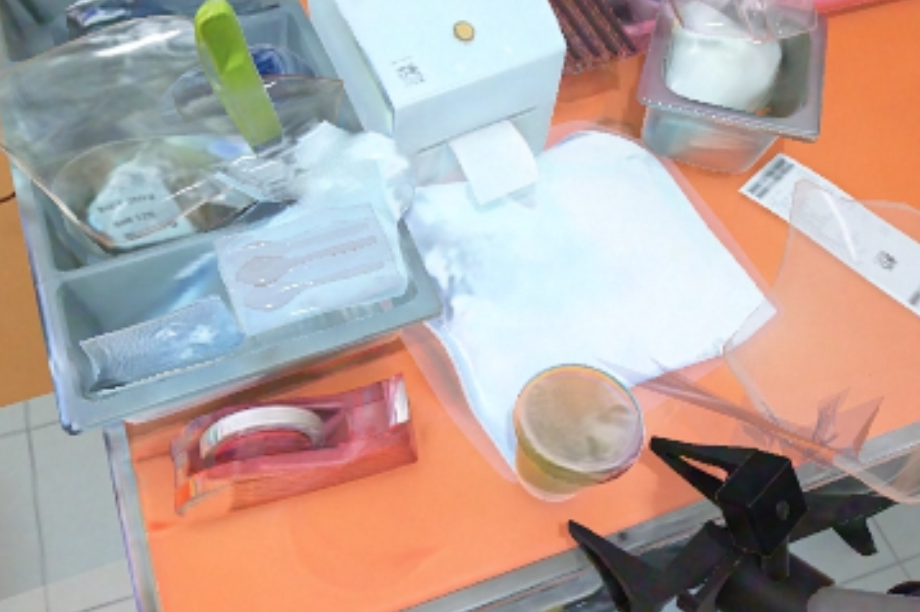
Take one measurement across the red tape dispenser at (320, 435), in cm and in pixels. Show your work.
True span ~ 17.9 cm
Opposite edges: (174, 475), (410, 411)
Apparent span = sqrt((410 - 174)**2 + (475 - 411)**2) = 245 px
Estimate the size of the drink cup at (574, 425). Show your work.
True span ~ 9.4 cm
Opposite edges: (515, 451), (634, 400)
Apparent span = sqrt((634 - 515)**2 + (451 - 400)**2) = 129 px
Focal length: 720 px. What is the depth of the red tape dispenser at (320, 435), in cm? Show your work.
Depth = focal length * true span / apparent span = 720 * 17.9 / 245 = 52.6 cm
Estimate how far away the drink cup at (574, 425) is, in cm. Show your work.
Depth = focal length * true span / apparent span = 720 * 9.4 / 129 = 52.5 cm
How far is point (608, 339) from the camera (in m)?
0.634
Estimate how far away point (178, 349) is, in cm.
50.7
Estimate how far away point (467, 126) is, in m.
0.642
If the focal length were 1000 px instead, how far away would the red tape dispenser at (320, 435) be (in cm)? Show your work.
Depth = focal length * true span / apparent span = 1000 * 17.9 / 245 = 73.1 cm
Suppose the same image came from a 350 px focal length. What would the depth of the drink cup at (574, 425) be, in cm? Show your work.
Depth = focal length * true span / apparent span = 350 * 9.4 / 129 = 25.5 cm
